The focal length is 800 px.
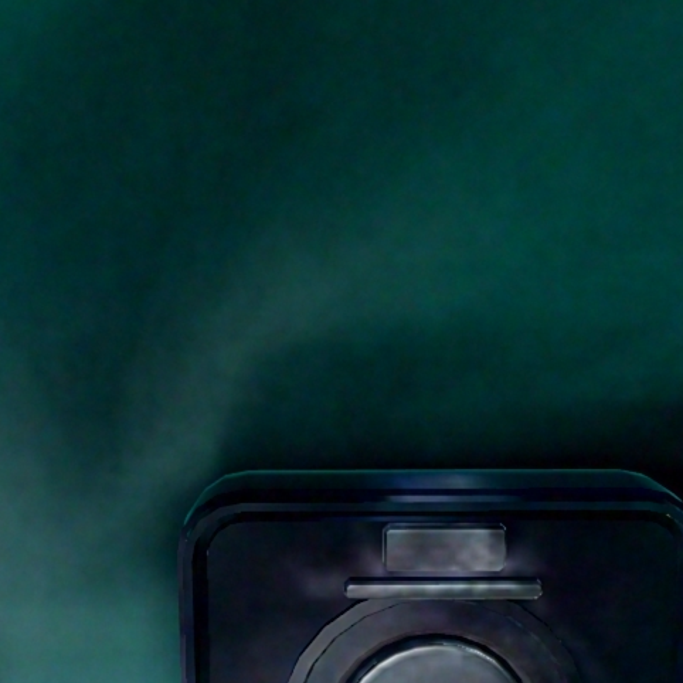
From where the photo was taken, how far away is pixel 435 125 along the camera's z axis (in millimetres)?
73

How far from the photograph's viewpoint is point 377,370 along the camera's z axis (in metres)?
0.077

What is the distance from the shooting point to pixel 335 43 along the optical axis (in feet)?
0.233

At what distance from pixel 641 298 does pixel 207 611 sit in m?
0.049

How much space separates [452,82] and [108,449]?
48mm

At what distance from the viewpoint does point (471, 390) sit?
0.077m

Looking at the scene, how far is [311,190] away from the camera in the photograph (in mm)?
73

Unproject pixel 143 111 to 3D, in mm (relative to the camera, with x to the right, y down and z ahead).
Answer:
(-18, -21, 71)

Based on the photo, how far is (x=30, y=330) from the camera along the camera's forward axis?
75 millimetres

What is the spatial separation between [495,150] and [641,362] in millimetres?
25

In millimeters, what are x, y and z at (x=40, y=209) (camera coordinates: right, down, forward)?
(-28, -12, 73)

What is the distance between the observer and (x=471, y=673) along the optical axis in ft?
0.234

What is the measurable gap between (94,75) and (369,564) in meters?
0.050

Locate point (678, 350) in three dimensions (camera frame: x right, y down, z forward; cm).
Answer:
(3.2, 0.1, 7.7)

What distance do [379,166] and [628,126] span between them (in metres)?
0.023

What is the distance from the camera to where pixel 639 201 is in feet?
0.245

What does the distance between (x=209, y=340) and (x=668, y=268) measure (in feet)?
0.144

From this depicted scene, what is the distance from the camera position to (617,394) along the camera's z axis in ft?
0.256
